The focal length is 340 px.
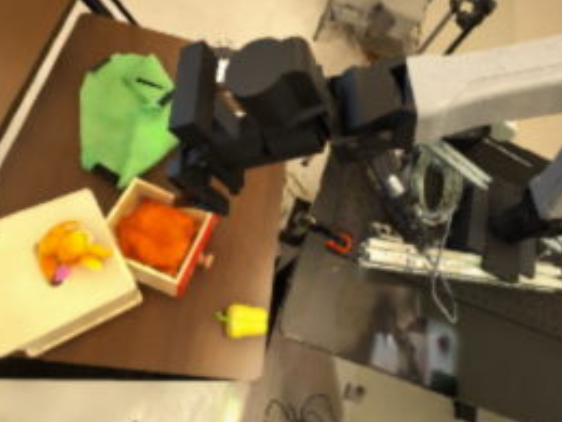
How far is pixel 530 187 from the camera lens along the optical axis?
53.0 cm

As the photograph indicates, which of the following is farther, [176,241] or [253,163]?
[176,241]

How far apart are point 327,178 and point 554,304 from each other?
501 mm

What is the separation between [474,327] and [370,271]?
0.213 meters

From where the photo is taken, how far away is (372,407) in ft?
4.060

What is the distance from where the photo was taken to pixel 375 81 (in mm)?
303

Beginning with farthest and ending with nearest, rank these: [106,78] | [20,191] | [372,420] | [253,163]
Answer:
[372,420] → [106,78] → [20,191] → [253,163]

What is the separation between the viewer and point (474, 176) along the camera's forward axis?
2.265 ft

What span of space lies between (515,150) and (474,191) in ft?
0.906

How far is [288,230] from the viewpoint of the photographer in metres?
0.644

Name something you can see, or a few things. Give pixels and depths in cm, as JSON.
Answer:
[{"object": "green cloth", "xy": [130, 107], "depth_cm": 62.1}, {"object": "yellow pepper", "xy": [245, 319], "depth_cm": 50.4}, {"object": "orange plush toy", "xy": [78, 239], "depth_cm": 39.4}]

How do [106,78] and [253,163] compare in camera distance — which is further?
[106,78]

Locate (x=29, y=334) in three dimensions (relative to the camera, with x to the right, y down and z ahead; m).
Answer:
(-0.271, 0.132, 0.374)

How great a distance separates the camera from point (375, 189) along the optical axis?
2.184ft

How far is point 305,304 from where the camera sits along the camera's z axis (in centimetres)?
55.8

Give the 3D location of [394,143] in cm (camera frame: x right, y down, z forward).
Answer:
(10.4, -6.2, 31.5)

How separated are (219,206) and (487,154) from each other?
0.696 m

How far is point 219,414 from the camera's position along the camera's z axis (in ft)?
3.635
